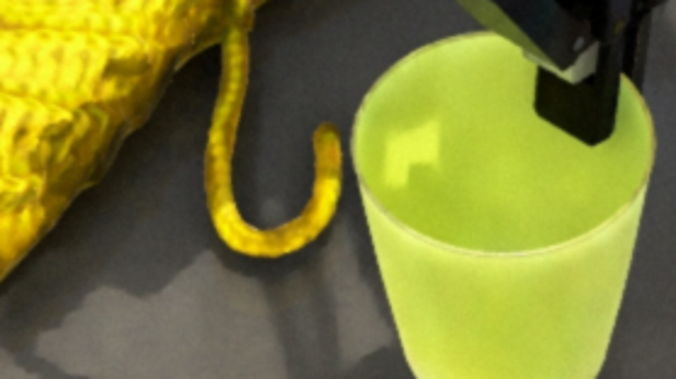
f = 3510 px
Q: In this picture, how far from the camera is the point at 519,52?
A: ~91.9cm
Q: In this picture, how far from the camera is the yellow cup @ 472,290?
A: ~87.9cm
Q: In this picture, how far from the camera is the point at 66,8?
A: ~107.5cm
